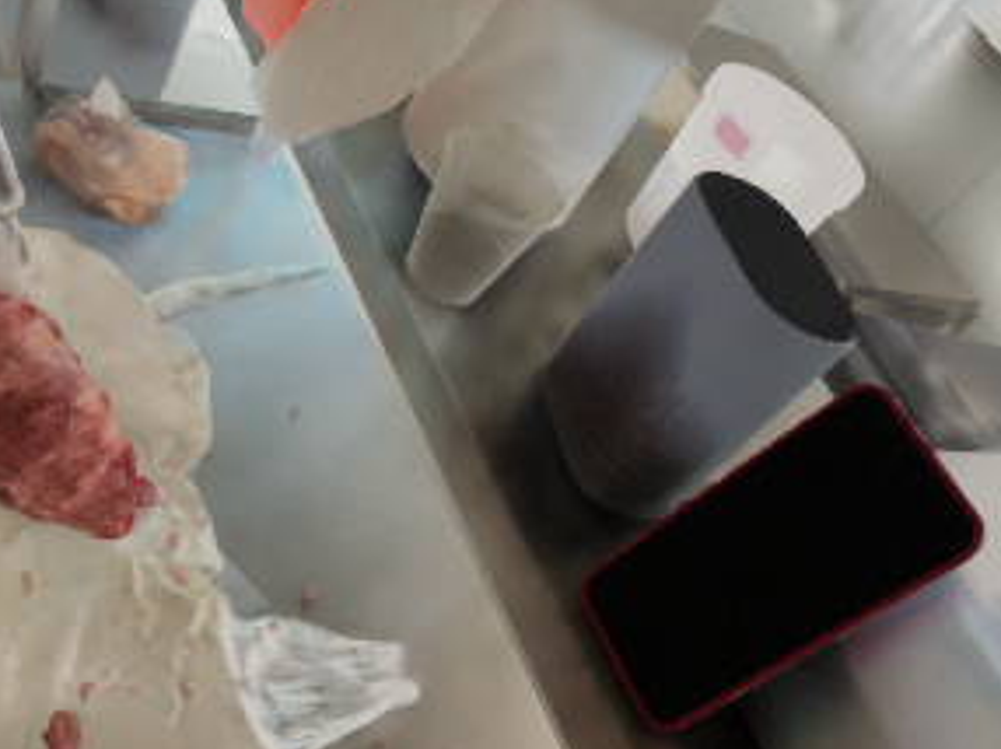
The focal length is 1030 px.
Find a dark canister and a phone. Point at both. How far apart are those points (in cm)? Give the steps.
Dark canister: pixel (708, 274), depth: about 43.8 cm
Phone: pixel (827, 516), depth: about 40.8 cm
Difference in the image plane: about 11.1 cm
Depth difference = 43.8 - 40.8 = 3.0 cm
Straight-line distance = sqrt(difference in the image plane^2 + depth difference^2) = sqrt(11.1^2 + 3.0^2) = 11.5 cm
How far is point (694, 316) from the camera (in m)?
0.444
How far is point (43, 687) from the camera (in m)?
0.754
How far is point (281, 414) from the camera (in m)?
1.037
